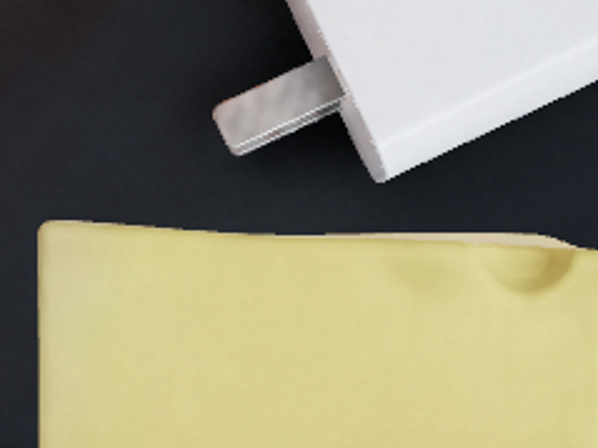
Question: What depth would a depth sensor at the camera report for the spot at x=203, y=381?
Answer: About 85mm from the camera.

Question: The spot at x=48, y=309 is how far from the spot at x=296, y=359?
Answer: About 15mm apart.

Question: The spot at x=111, y=446 — depth?
Answer: Roughly 85mm from the viewpoint.

Question: The spot at x=536, y=188 farther than the spot at x=121, y=379 by?
Answer: 111mm behind.

